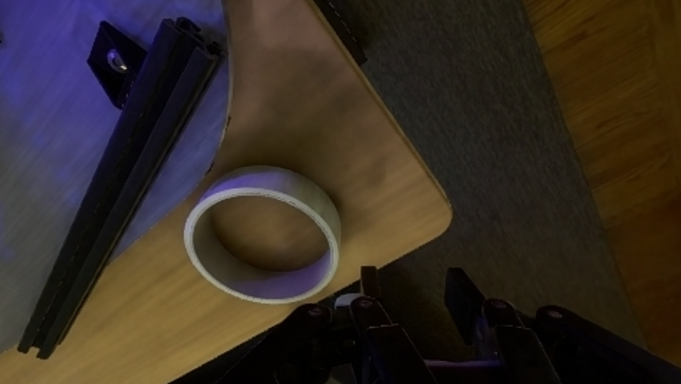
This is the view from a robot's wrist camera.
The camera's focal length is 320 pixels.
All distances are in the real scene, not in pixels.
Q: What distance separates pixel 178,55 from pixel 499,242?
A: 121.4cm
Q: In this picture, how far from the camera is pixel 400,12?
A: 81.2cm
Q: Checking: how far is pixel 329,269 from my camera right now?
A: 18.5cm
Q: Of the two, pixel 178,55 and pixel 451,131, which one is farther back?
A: Pixel 451,131
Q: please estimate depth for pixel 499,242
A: 112.6cm
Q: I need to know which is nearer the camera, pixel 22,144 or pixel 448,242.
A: Pixel 22,144
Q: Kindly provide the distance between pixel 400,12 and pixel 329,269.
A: 79.8cm
